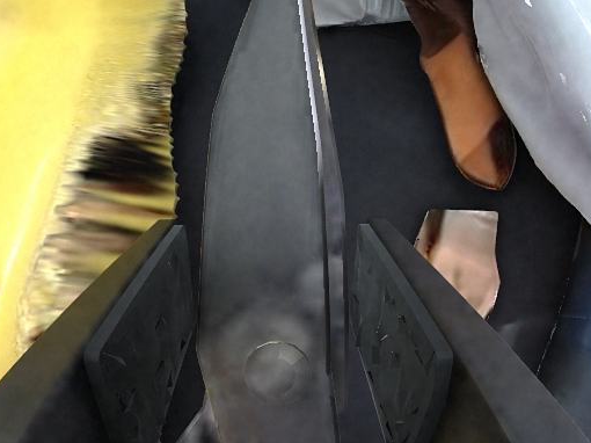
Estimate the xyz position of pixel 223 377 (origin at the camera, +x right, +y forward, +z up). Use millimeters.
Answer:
(-16, 77, -34)

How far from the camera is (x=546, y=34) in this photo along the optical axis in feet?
0.475

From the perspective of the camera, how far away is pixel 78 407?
1.23 inches

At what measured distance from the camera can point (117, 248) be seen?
17.3 cm

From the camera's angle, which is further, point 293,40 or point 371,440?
point 371,440

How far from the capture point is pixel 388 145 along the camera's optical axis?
274 mm

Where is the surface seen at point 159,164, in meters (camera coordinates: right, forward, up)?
(-0.085, 0.226, 0.037)

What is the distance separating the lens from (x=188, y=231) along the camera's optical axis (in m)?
0.280

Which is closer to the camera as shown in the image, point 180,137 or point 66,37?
point 66,37

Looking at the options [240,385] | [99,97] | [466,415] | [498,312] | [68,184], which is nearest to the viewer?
[466,415]

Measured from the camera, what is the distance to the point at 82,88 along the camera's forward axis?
21.3 cm

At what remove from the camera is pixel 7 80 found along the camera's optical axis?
22.8 cm

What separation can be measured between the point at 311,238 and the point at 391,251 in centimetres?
2.3

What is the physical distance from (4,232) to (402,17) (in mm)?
333

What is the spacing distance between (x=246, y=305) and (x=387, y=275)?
3.6 centimetres

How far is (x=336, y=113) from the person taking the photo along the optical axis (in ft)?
0.935

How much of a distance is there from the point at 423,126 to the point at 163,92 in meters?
0.198
